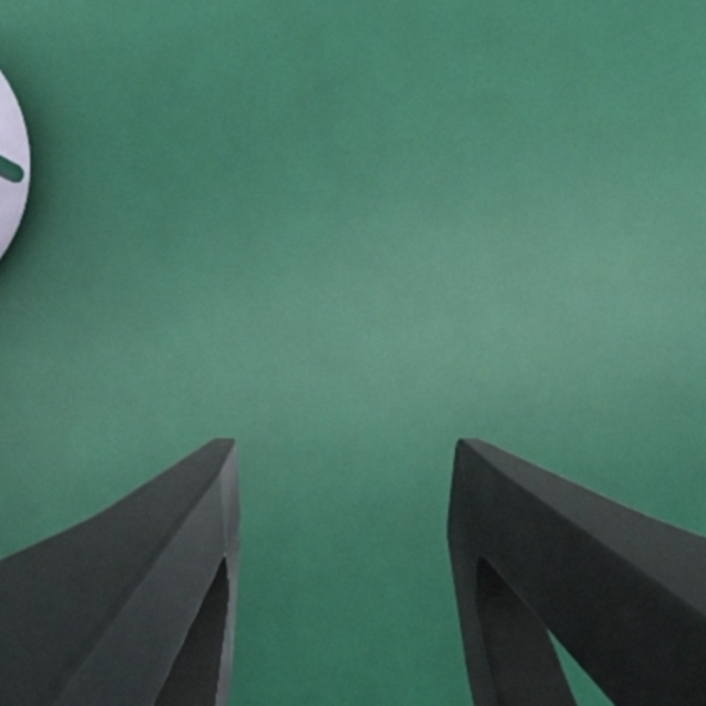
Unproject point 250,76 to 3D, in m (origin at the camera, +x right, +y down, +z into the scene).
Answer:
(-0.023, -0.061, 0.162)

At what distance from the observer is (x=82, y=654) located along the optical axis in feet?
0.11

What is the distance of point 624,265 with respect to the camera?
16.0 cm

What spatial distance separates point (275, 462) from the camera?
15.2 cm

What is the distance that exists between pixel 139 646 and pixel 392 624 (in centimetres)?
11.6

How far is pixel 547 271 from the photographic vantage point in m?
0.16

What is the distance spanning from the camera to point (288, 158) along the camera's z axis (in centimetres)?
16.0

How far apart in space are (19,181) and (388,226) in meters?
0.08

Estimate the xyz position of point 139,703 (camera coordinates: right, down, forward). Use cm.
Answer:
(-1.2, 2.0, 4.2)

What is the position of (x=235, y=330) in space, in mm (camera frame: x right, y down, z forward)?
(-25, -5, 155)

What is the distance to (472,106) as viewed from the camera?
0.536 feet

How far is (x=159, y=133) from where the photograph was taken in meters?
0.16

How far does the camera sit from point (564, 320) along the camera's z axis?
0.520 feet

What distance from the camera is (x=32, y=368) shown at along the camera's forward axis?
0.15 meters

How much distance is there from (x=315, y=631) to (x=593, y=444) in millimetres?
69

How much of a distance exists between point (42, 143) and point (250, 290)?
0.06 m

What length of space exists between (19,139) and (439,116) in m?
0.09
